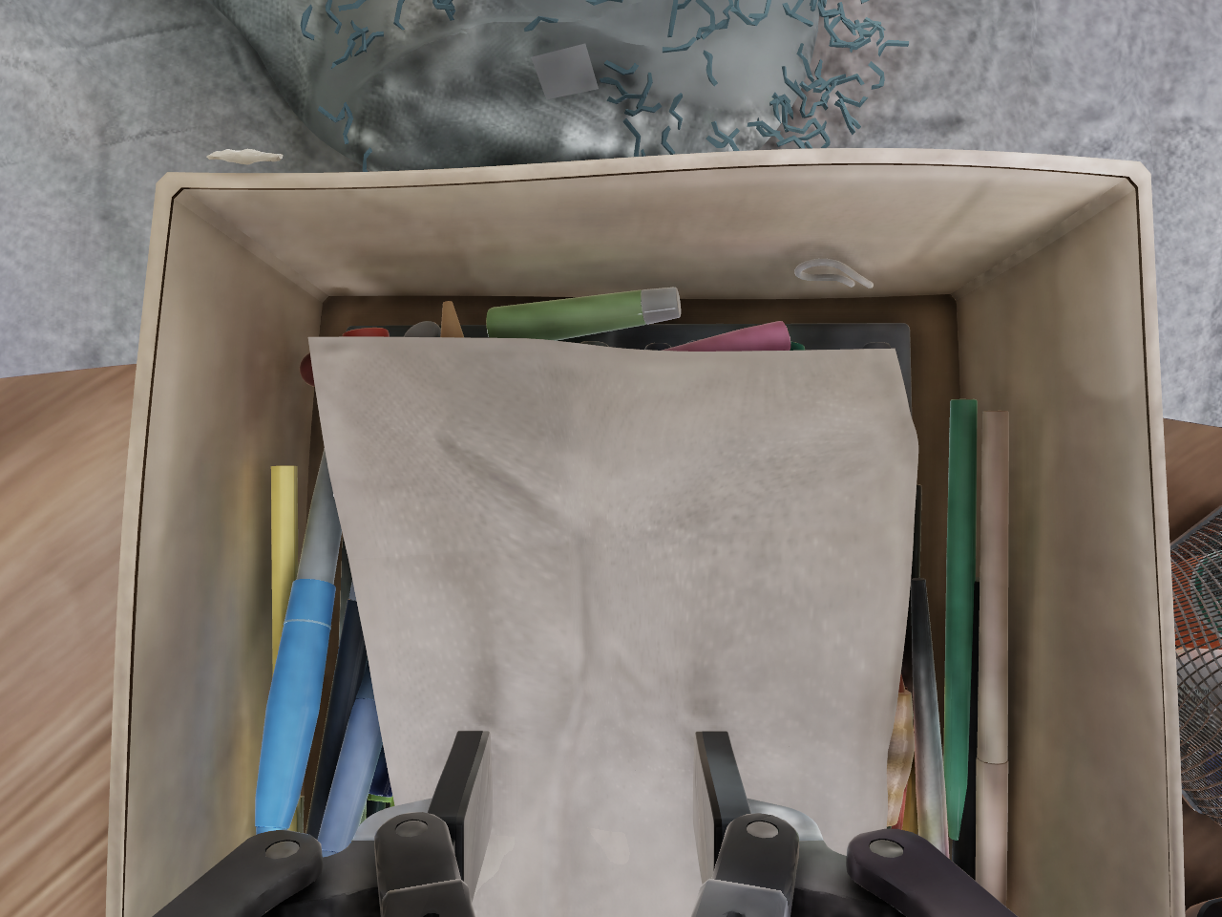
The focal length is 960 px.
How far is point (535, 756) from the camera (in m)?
0.214
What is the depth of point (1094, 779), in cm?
20.6
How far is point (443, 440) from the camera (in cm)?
22.5
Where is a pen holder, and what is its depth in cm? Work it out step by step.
Pixel: (1189, 541)
Edges: (1195, 524), (1195, 810)
Span in pixels = 810 - 524 = 286 px
Real span ≈ 8.3 cm
Distance = focal length * real span / span in pixels = 960 * 8.3 / 286 = 27.9 cm
